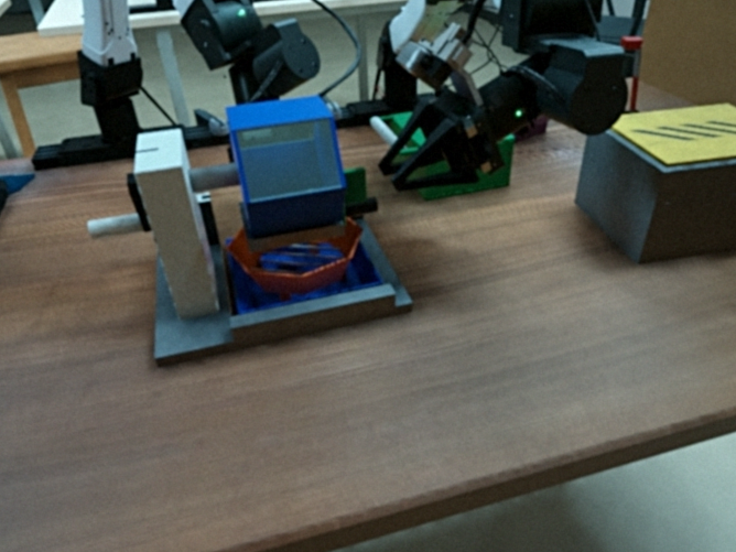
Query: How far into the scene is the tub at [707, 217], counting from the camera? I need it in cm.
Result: It's about 62.4 cm away.
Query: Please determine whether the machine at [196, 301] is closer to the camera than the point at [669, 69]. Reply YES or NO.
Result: YES.
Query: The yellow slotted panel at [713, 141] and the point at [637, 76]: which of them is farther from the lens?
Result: Farther: the point at [637, 76]
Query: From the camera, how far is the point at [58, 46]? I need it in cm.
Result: I'd estimate 165.3 cm.
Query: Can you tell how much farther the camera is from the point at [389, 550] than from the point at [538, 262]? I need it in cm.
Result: Around 48.8 cm deeper.
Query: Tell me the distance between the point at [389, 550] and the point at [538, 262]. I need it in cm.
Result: approx 76.7 cm
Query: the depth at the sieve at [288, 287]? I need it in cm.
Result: About 58.2 cm from the camera.
